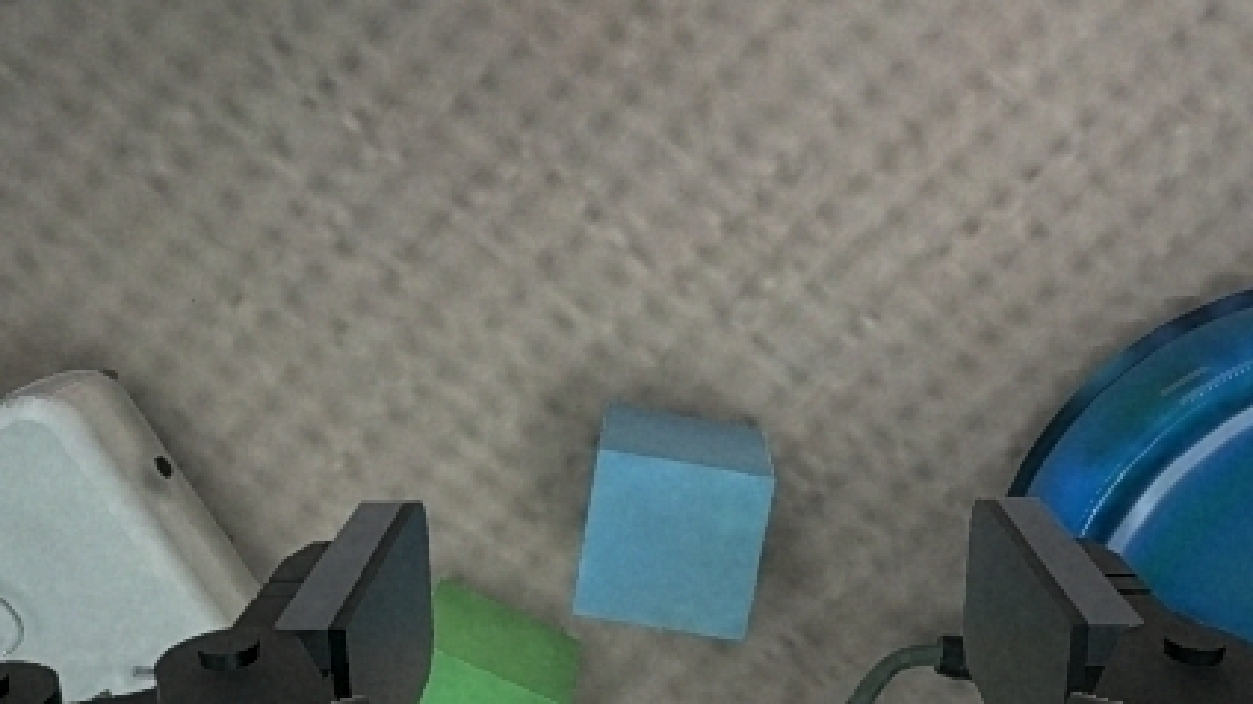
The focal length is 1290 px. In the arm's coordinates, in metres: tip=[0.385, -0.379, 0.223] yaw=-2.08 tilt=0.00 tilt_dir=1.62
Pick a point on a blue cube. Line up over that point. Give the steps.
Blue cube: pixel (690, 575)
Going straight down, the gripper lands at: (687, 335)
Offset right in the picture ~ 0.000 m
Offset up in the picture ~ -0.041 m
Picture right, in the arm's axes = (cos(yaw), sin(yaw)) = (cos(-2.08), sin(-2.08)) = (-0.487, -0.873)
Picture up, in the arm's axes = (-sin(yaw), cos(yaw)) = (0.873, -0.487)
Move = offset right * picture right + offset up * picture up = 0.000 * (-0.487, -0.873) + (-0.041) * (0.873, -0.487) = (-0.036, 0.020) m
Goal = tip + move = (0.385, -0.379) + (-0.036, 0.020) = (0.349, -0.359) m
Length of the move = sqrt((-0.036)**2 + 0.020**2) = 0.041 m
Lined up before moving (within 0.02 m)? 0.041 >= 0.02, so no
